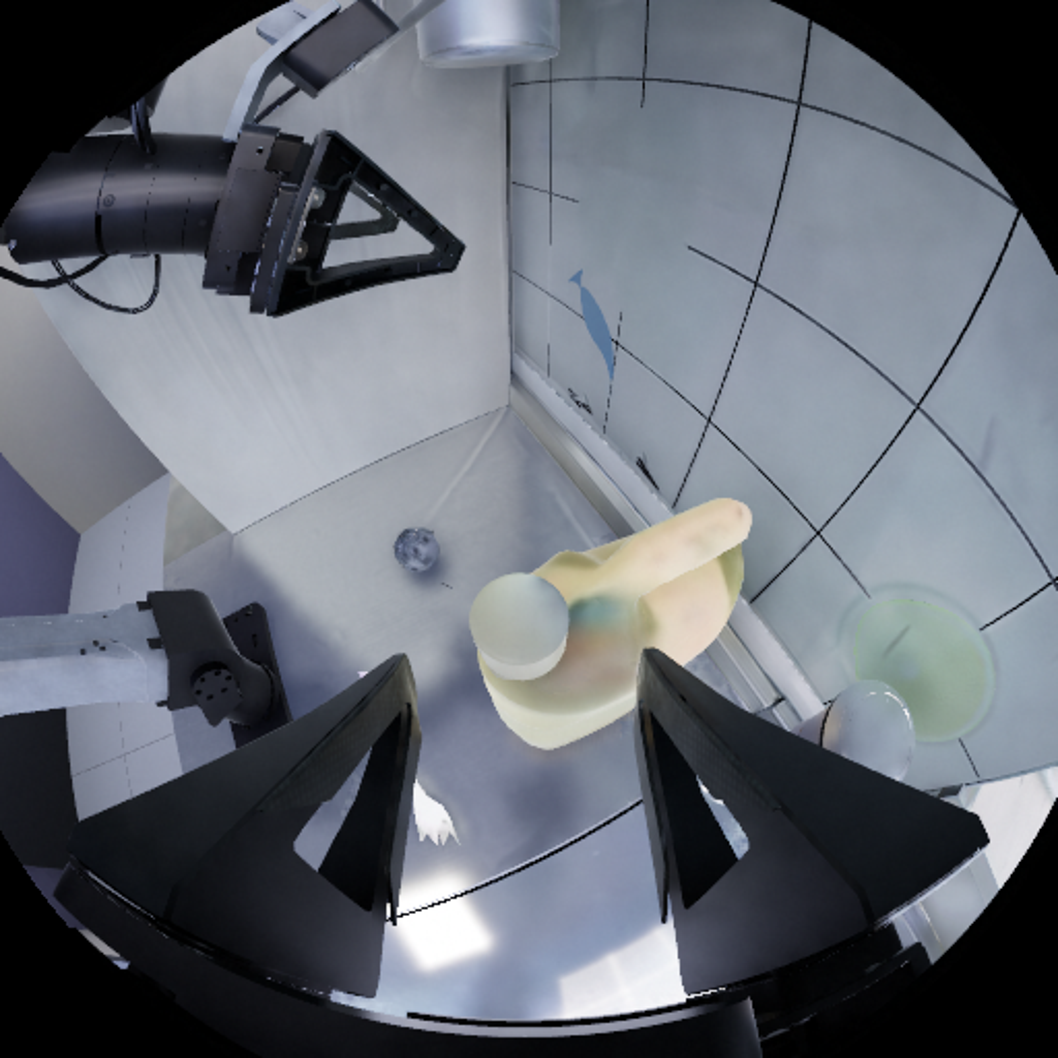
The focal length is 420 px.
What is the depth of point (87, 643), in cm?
15.2
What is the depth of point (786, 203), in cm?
12.3
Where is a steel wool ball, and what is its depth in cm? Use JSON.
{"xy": [412, 540], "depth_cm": 38.8}
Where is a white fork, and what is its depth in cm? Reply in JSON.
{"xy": [428, 819], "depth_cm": 27.5}
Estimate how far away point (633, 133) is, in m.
0.16
